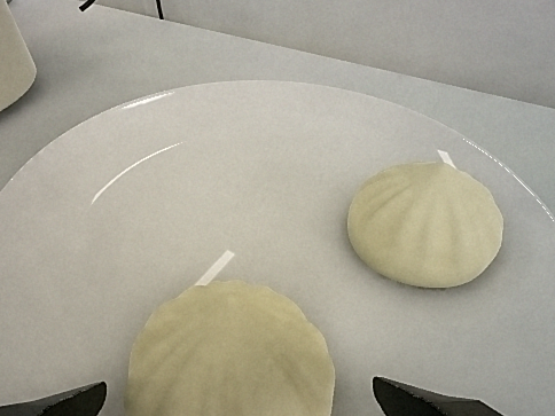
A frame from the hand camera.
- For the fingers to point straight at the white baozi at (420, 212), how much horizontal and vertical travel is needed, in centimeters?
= 8.6 right; 6.5 up
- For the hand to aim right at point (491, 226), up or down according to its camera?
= up
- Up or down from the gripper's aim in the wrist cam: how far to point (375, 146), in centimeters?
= 12.9 up
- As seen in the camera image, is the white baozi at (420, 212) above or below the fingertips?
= above
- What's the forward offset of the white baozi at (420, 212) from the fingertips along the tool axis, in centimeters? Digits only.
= 3.9
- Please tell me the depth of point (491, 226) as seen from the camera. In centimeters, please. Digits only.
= 16.1
